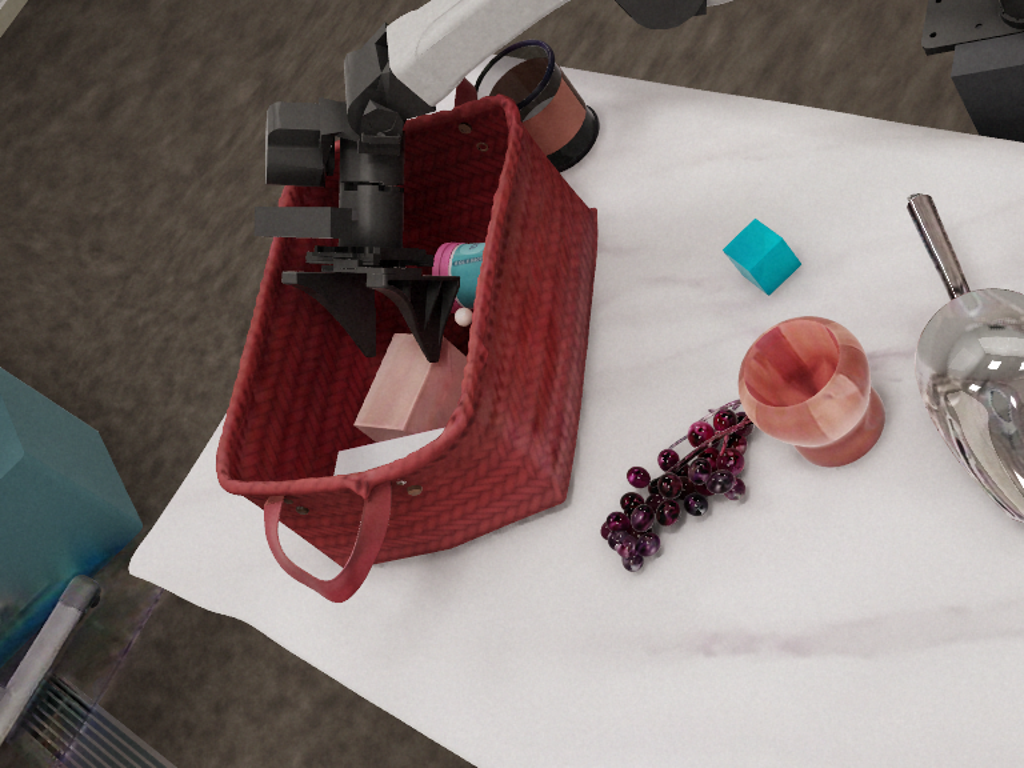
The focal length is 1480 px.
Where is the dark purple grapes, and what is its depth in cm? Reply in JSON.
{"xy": [631, 532], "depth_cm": 117.8}
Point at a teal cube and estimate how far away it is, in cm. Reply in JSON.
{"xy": [747, 248], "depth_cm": 123.1}
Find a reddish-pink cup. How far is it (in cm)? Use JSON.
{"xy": [808, 378], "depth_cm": 113.0}
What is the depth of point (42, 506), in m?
2.571
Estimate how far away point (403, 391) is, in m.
1.338
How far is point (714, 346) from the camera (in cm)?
125.2
